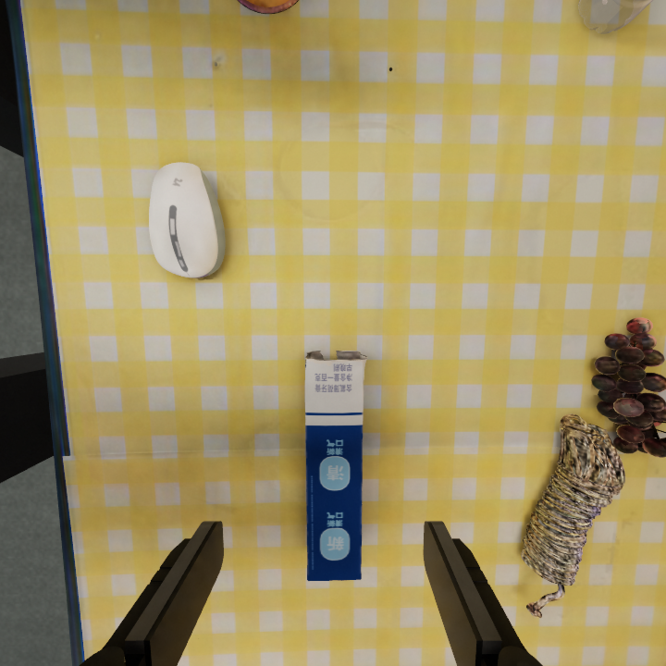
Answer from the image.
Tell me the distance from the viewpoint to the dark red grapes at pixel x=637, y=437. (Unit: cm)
23.1

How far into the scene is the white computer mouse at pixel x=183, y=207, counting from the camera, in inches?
8.0

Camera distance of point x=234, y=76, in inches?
8.8

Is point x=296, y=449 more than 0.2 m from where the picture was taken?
yes

